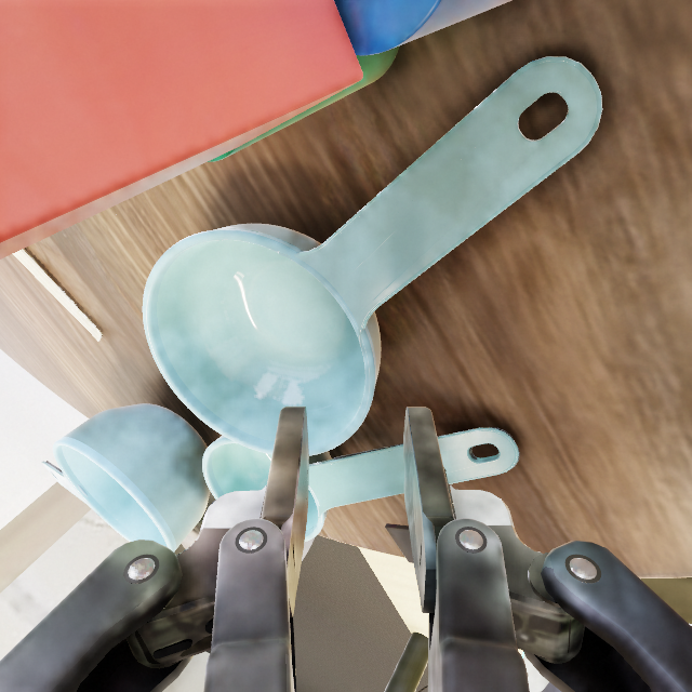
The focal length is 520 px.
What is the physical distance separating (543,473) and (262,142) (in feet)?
0.482

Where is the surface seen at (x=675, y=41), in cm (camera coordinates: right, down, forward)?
(6.3, -5.8, 10.0)

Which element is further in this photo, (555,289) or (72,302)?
(72,302)

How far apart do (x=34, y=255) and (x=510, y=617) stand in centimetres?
30.9

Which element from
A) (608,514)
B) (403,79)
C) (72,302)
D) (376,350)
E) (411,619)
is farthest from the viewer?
(411,619)

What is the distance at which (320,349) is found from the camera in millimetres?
196

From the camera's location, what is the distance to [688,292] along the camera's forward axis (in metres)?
0.124

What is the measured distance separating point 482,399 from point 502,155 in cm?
8.8

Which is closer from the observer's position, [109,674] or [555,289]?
[109,674]

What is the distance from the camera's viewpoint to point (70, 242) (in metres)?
0.265

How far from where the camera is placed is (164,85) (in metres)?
0.048

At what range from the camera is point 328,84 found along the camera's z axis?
0.065 m

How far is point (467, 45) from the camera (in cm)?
11.9

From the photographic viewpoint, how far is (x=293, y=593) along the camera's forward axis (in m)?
0.107

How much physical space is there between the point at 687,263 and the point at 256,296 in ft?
0.443

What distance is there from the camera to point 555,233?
132 millimetres

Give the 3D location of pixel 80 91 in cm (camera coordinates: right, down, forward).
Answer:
(-2.1, -2.0, 4.2)
